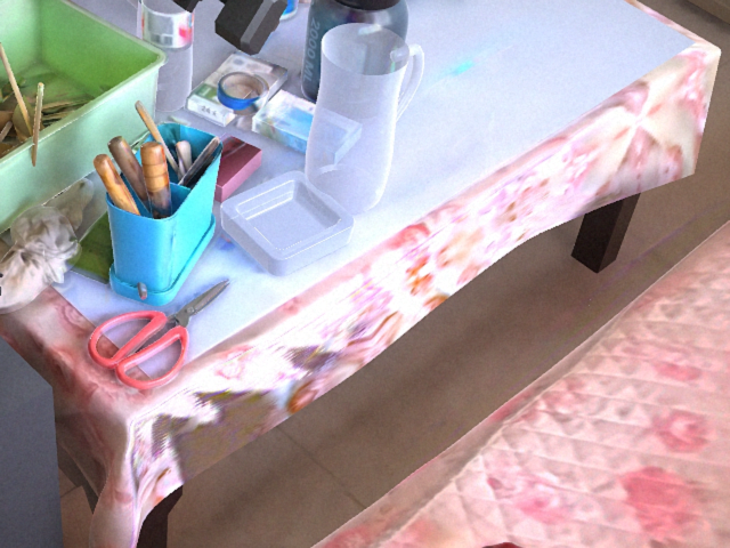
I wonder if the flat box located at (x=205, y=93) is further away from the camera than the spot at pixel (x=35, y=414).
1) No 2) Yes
2
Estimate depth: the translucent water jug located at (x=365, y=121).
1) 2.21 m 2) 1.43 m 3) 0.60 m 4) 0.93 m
2
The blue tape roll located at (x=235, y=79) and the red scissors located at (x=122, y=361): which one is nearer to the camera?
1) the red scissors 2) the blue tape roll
1
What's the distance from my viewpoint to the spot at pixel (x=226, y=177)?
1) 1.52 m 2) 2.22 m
1
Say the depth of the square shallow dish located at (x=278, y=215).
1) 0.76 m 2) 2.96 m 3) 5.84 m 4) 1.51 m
4
